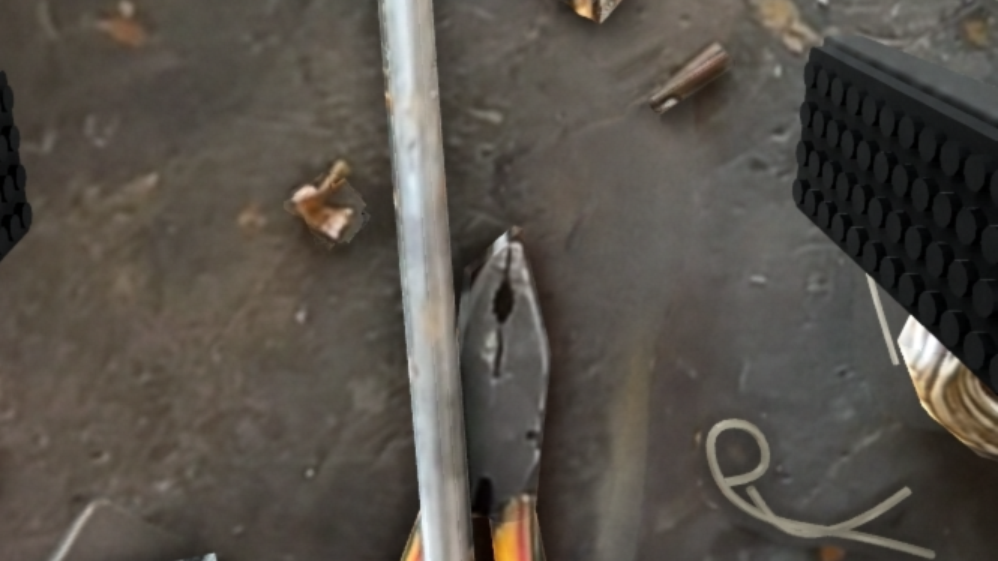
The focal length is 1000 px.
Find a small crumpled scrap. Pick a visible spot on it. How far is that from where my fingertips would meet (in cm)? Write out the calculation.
Where the fingertips would meet: at (410, 103), depth ~ 13.6 cm
Small crumpled scrap: at (339, 218), depth ~ 27.2 cm
Ahead = object depth - fingertip depth = 27.2 - 13.6 = 13.6 cm
Right of the fingertips ~ -2.1 cm
Down from the fingertips ~ 2.2 cm
Total distance = sqrt(ahead**2 + right**2 + down**2) = sqrt(13.6**2 + (-2.1)**2 + 2.2**2) = 13.9 cm
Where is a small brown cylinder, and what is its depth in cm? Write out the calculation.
Position in the image: (700, 78)
Edge pixels: (651, 108), (732, 56)
Apparent size = sqrt((732 - 651)**2 + (108 - 56)**2) = 96 px
True size ~ 2.8 cm
Distance = focal length * true size / apparent size = 1000 * 2.8 / 96 = 29.2 cm
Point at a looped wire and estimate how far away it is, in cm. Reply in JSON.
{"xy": [857, 536], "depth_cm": 31.2}
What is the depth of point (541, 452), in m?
0.28
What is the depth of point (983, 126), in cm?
8.5
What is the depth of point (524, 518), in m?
0.28
